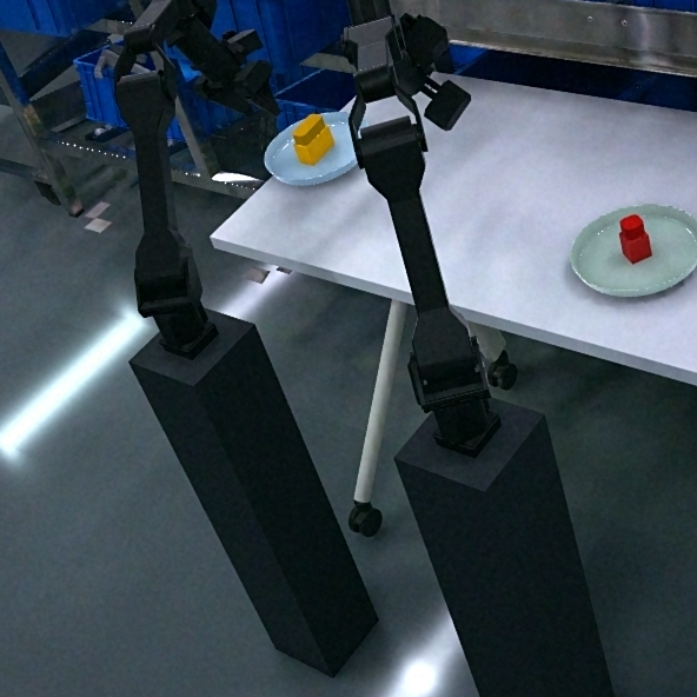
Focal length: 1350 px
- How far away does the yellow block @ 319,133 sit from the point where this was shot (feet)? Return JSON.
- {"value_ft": 7.3}
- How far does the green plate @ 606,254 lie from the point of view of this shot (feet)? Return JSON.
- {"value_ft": 6.1}
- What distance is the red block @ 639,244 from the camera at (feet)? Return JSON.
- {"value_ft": 6.0}
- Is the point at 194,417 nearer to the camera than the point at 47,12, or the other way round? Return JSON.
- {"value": "point at 194,417"}
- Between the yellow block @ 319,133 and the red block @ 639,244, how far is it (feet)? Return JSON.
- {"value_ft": 2.1}
